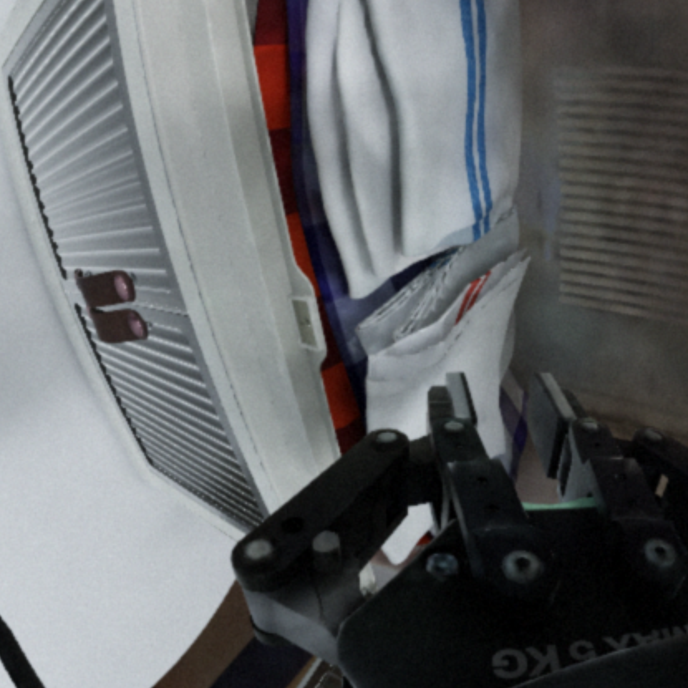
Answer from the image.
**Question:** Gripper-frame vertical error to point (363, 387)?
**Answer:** Down: 3.4 centimeters

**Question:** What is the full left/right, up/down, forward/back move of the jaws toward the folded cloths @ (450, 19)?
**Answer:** Left: 1.5 centimeters, then up: 15.0 centimeters, then forward: 4.3 centimeters

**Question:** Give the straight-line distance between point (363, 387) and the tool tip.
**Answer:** 10.4 centimeters

